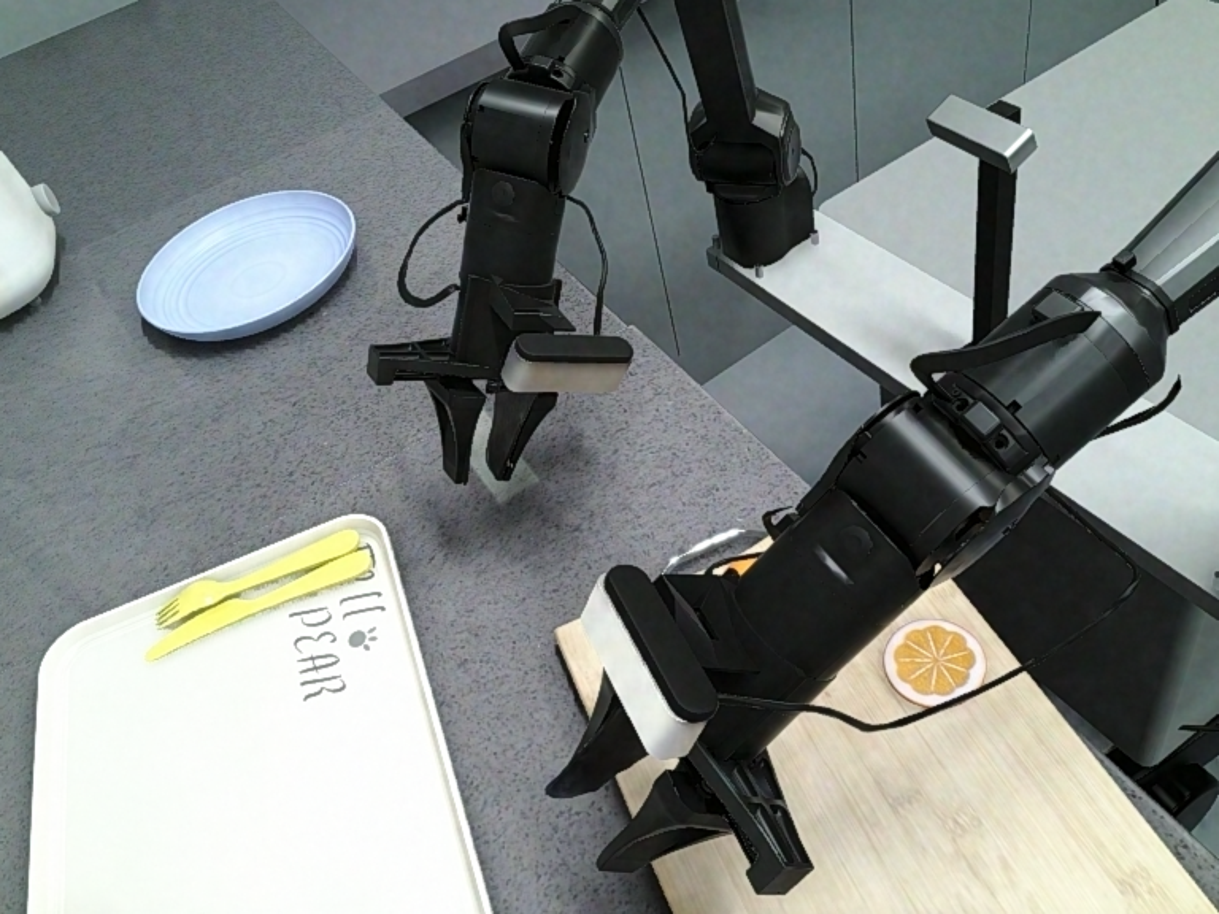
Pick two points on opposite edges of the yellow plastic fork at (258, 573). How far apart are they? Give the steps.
Physical size ≈ 15.3 cm
Edges: (157, 614), (357, 534)
Size in pixels = sqrt((357 - 157)^2 + (614 - 534)^2) = 215 px
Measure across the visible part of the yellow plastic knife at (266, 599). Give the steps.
Physical size ≈ 16.5 cm
Edges: (152, 646), (371, 557)
Size in pixels = sqrt((371 - 152)^2 + (646 - 557)^2) = 236 px
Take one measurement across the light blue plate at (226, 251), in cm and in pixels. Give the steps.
Physical size ≈ 22.1 cm
Edges: (144, 318), (352, 214)
Size in pixels = sqrt((352 - 144)^2 + (318 - 214)^2) = 233 px
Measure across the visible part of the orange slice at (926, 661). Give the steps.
Physical size ≈ 5.7 cm
Edges: (887, 678), (978, 641)
Size in pixels = sqrt((978 - 887)^2 + (678 - 641)^2) = 98 px
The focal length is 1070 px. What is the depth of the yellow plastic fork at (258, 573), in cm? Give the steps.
Distance = focal length * physical size / size in pixels = 1070 * 15.3 / 215 = 76.1 cm
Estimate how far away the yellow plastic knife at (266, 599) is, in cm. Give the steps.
Distance = focal length * physical size / size in pixels = 1070 * 16.5 / 236 = 74.8 cm
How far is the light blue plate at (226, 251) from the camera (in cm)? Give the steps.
Distance = focal length * physical size / size in pixels = 1070 * 22.1 / 233 = 101.5 cm
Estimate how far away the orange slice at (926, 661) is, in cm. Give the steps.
Distance = focal length * physical size / size in pixels = 1070 * 5.7 / 98 = 62.2 cm
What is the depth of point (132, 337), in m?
1.035
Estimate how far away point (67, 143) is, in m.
1.366
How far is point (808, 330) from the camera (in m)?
1.028
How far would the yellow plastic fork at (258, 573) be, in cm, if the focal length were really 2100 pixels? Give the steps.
Distance = focal length * physical size / size in pixels = 2100 * 15.3 / 215 = 149.4 cm
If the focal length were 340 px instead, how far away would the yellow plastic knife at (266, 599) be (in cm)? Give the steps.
Distance = focal length * physical size / size in pixels = 340 * 16.5 / 236 = 23.8 cm
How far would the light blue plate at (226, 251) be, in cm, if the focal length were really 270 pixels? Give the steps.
Distance = focal length * physical size / size in pixels = 270 * 22.1 / 233 = 25.6 cm
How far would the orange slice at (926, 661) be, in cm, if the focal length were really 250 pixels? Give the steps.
Distance = focal length * physical size / size in pixels = 250 * 5.7 / 98 = 14.5 cm
